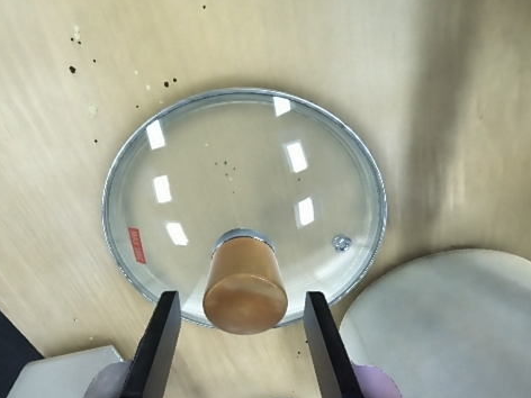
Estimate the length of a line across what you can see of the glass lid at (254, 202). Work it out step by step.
Physical size ≈ 16.4 cm
Opposite edges: (120, 270), (367, 147)
Apparent size = √((367 - 120)² + (270 - 147)²) = 276 px
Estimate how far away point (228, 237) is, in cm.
10.8
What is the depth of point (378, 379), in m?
0.067
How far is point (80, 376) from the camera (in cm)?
16.4
